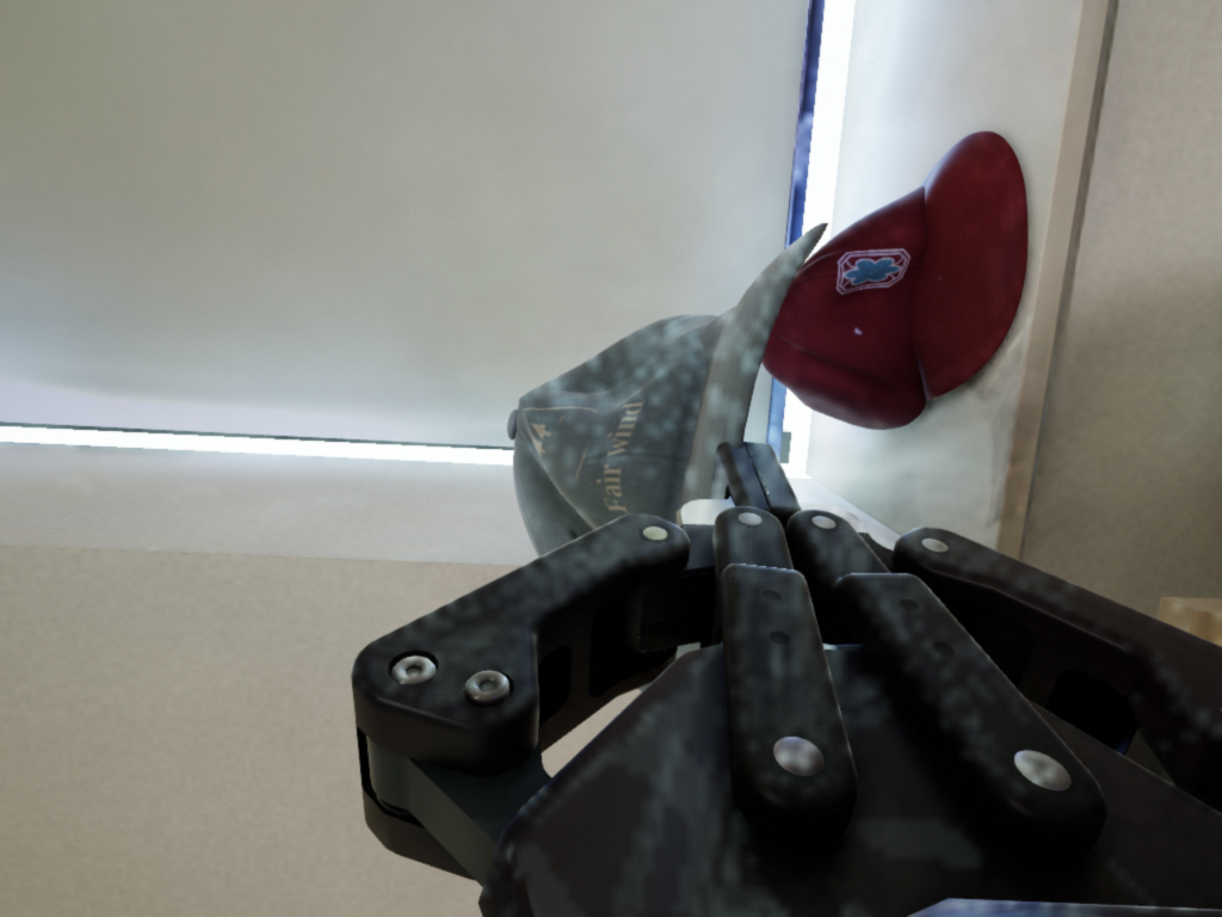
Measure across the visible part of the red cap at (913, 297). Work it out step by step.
Real size ≈ 21.5 cm
Edge pixels: (791, 392), (1027, 211)
Size in pixels = √((1027 - 791)² + (392 - 211)²) = 297 px
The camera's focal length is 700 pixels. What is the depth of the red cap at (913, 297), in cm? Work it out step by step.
Depth = focal length · real size / size in pixels = 700 · 21.5 / 297 = 50.7 cm
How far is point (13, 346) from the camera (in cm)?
78.1
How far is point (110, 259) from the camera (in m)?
0.769
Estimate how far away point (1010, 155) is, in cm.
45.6
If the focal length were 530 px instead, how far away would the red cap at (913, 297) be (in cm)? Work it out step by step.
Depth = focal length · real size / size in pixels = 530 · 21.5 / 297 = 38.4 cm
